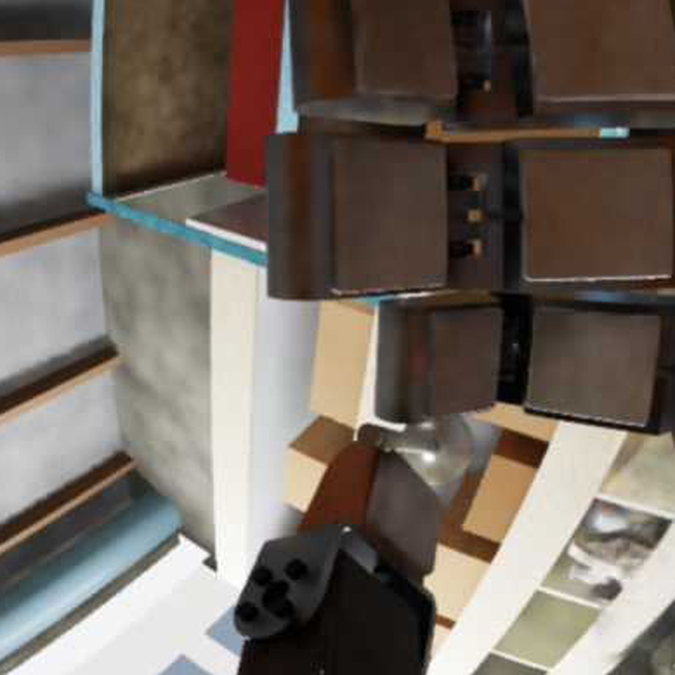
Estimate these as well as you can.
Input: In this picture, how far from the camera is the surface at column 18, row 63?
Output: 1.40 m
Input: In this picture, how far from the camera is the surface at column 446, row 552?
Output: 1.22 m
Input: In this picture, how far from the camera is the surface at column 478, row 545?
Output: 1.22 m
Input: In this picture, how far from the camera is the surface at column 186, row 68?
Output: 1.09 m
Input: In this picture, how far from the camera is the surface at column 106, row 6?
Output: 0.82 m
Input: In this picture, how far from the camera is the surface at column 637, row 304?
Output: 0.11 m
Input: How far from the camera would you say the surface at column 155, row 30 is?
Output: 0.96 m
